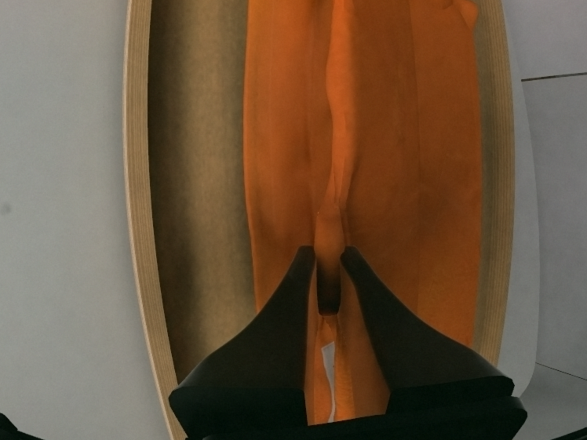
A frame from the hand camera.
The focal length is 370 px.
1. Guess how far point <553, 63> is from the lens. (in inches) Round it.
11
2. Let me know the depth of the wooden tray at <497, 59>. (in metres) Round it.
0.24
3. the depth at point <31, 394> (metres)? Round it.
0.13
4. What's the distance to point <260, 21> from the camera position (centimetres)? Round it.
15
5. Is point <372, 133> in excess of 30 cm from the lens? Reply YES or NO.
NO
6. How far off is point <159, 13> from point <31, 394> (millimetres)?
183
